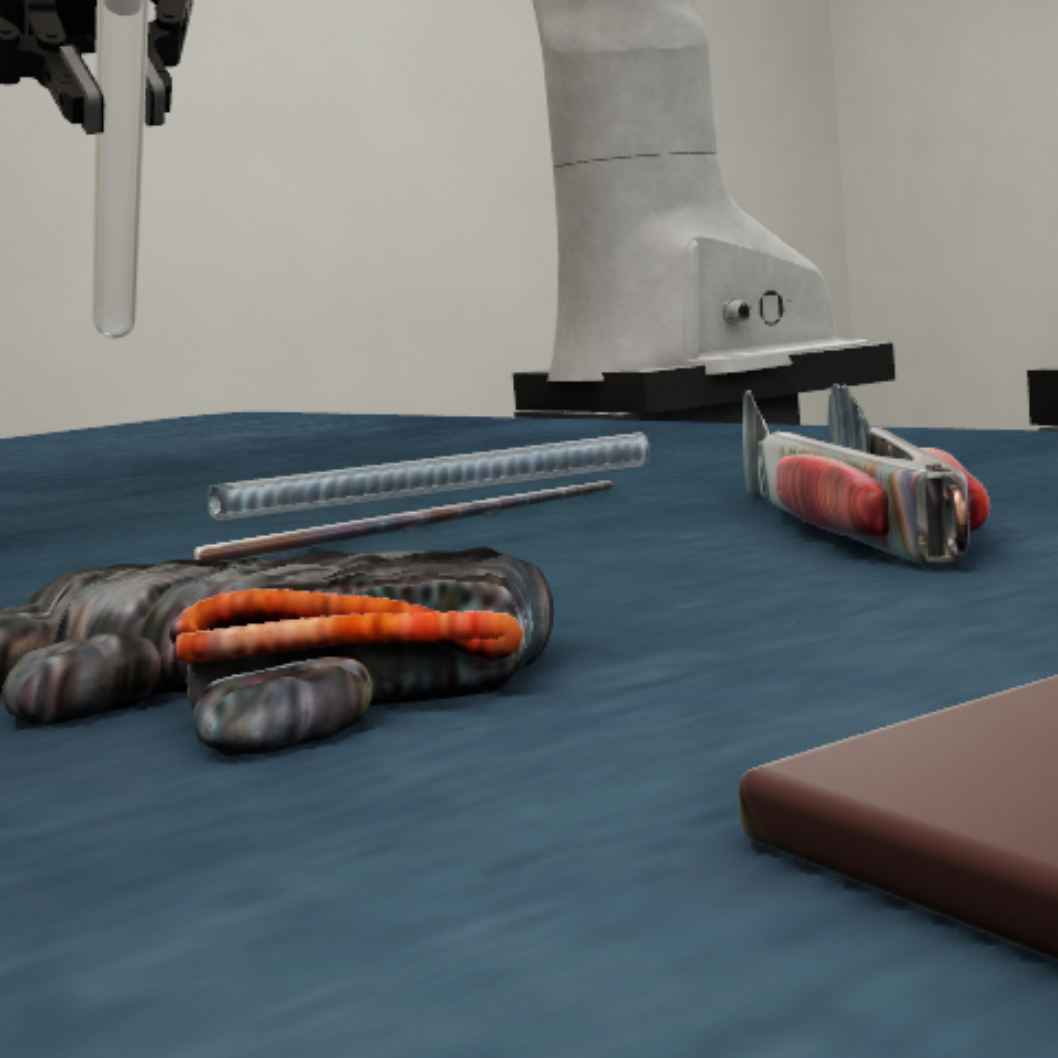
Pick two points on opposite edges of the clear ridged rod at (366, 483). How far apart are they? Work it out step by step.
Physical size ≈ 18.7 cm
Edge pixels: (207, 504), (650, 446)
Size in pixels = √((650 − 207)² + (504 − 446)²) = 447 px
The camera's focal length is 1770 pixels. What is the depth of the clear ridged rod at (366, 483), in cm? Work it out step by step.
Distance from the camera = focal length × physical size ÷ size in pixels = 1770 × 18.7 ÷ 447 = 74.0 cm
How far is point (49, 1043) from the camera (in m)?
0.201
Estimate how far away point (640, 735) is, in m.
0.316
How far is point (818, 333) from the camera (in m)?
1.211
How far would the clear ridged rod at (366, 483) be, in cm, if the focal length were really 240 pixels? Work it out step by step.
Distance from the camera = focal length × physical size ÷ size in pixels = 240 × 18.7 ÷ 447 = 10.0 cm
